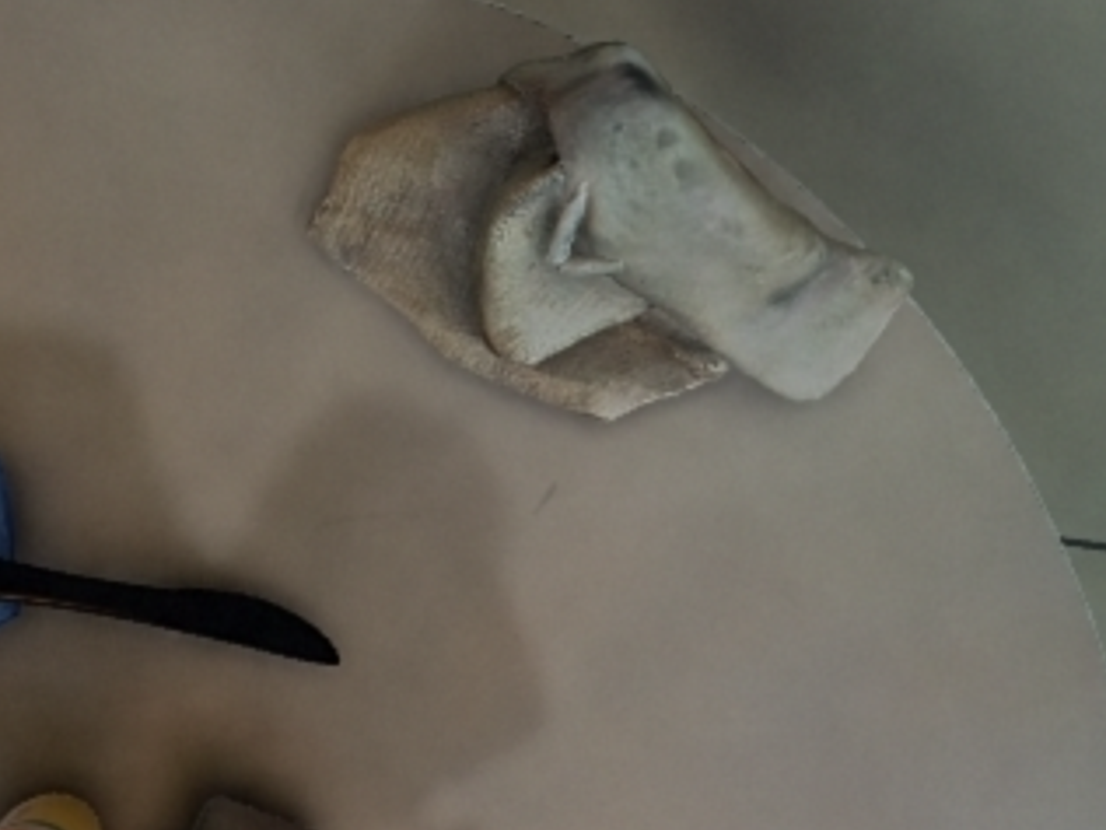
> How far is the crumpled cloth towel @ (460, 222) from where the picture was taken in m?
about 0.332 metres
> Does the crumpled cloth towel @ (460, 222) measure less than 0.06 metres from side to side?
no
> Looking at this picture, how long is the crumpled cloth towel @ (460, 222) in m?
about 0.211 metres
